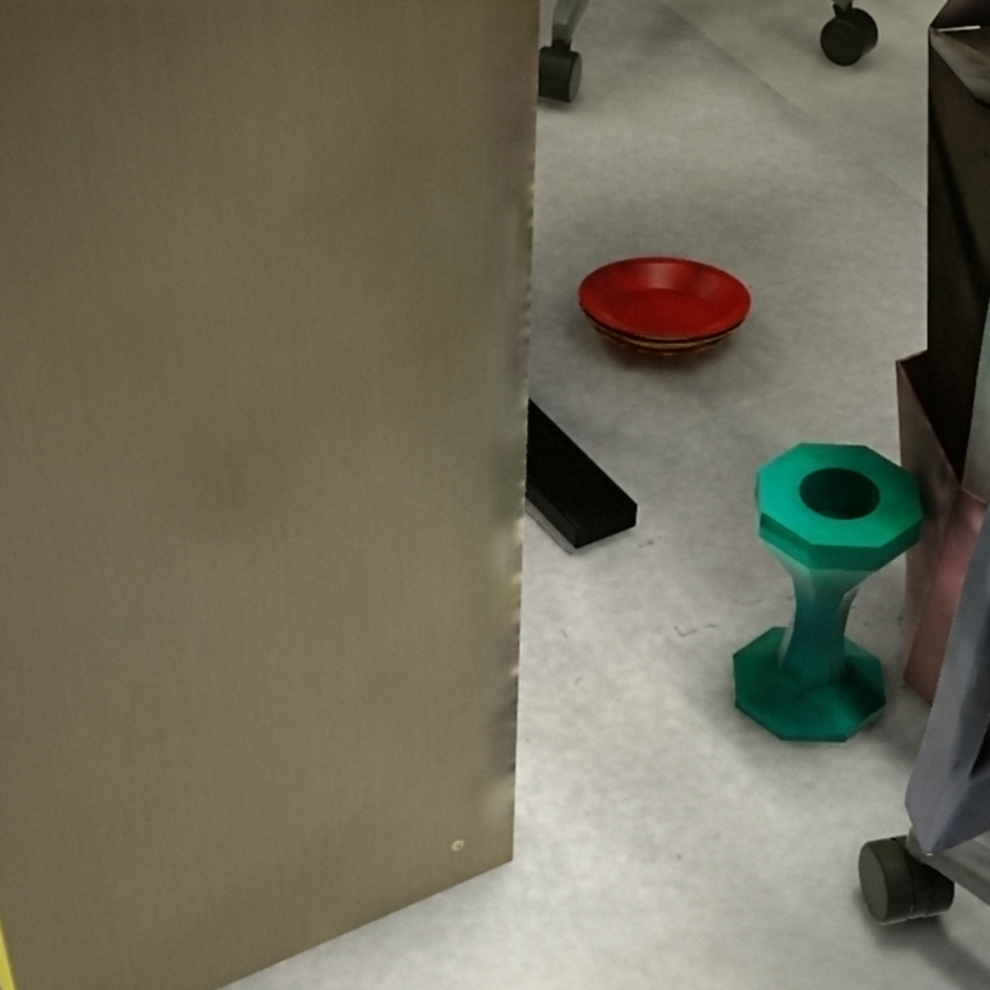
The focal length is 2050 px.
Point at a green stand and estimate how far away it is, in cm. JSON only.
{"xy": [830, 691], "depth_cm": 171.1}
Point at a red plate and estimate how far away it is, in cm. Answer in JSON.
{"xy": [678, 290], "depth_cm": 215.1}
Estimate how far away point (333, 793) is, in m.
1.426
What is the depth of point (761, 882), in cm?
159.2
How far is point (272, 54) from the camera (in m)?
1.041
